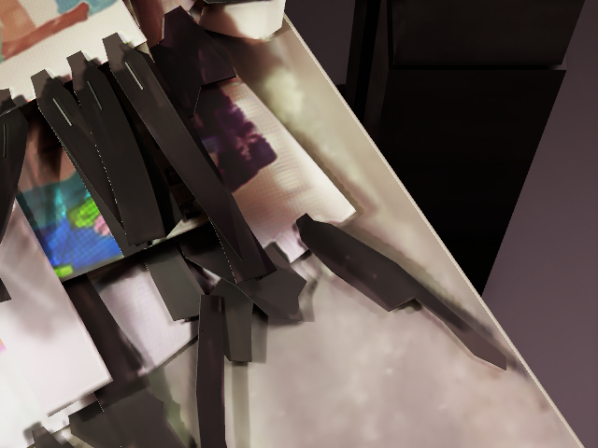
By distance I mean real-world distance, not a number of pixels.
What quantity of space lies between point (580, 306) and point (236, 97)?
24.13 inches

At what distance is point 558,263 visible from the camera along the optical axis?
1.23 metres

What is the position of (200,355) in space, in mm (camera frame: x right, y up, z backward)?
(-30, -41, -617)

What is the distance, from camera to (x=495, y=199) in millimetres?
1056

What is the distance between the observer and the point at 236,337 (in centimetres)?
62.3

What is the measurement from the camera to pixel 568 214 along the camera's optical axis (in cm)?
124.5

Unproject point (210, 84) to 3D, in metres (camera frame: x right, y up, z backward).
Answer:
(-0.029, 0.045, -0.649)

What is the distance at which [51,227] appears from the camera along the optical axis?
24.61 inches

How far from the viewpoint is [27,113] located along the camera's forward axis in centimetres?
63.8

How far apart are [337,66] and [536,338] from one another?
0.708 feet

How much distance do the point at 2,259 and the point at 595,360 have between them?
658 mm

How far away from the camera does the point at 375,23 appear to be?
106.9cm

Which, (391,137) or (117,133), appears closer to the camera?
(117,133)

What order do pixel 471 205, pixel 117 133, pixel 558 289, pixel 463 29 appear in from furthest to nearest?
1. pixel 558 289
2. pixel 471 205
3. pixel 463 29
4. pixel 117 133

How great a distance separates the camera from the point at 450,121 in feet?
3.12

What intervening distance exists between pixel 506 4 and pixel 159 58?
231mm

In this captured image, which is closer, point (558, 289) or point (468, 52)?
point (468, 52)
